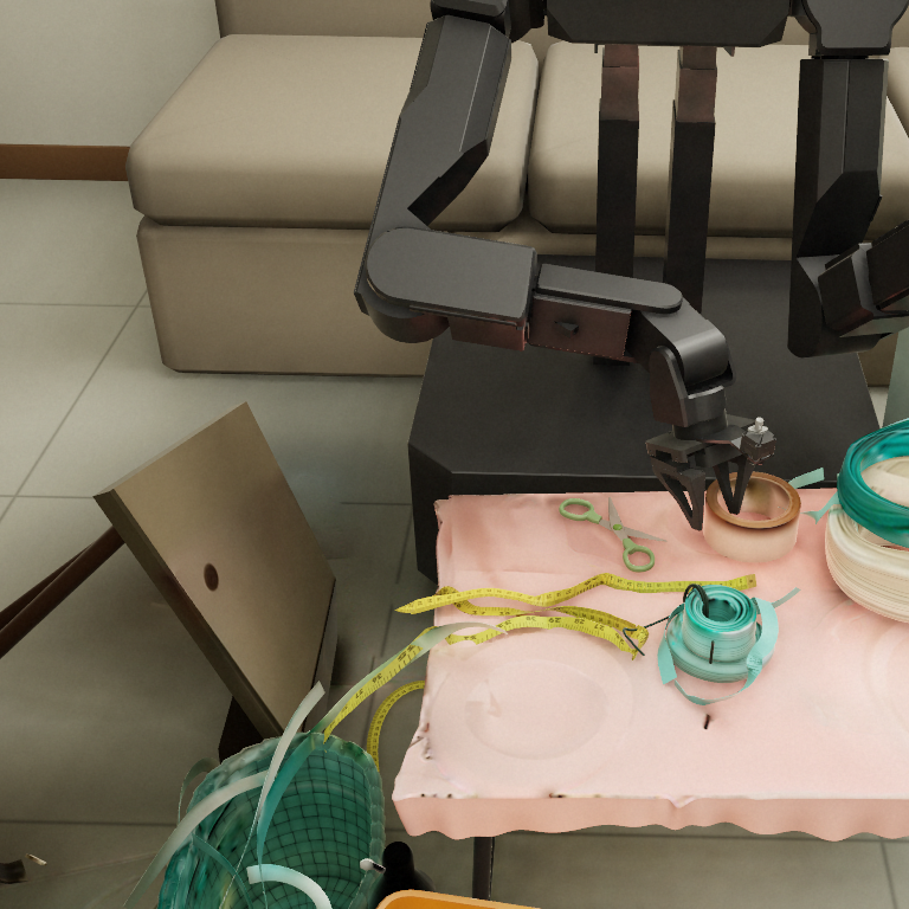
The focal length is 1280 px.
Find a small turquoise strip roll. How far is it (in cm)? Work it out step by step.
Pixel: (720, 652)
Edges: (701, 586), (704, 680)
Span in pixels = √((704 − 701)² + (680 − 586)²) = 94 px
Actual span ≈ 8.9 cm
Depth = focal length × actual span / span in pixels = 1280 × 8.9 / 94 = 121.2 cm
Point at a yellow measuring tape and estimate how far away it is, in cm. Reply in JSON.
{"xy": [637, 586], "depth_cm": 131.7}
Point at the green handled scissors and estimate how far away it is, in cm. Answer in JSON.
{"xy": [616, 521], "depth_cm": 140.1}
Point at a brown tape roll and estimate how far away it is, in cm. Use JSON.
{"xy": [760, 497], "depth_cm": 141.2}
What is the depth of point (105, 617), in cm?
171.1
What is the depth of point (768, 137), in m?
2.031
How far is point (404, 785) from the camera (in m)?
1.103
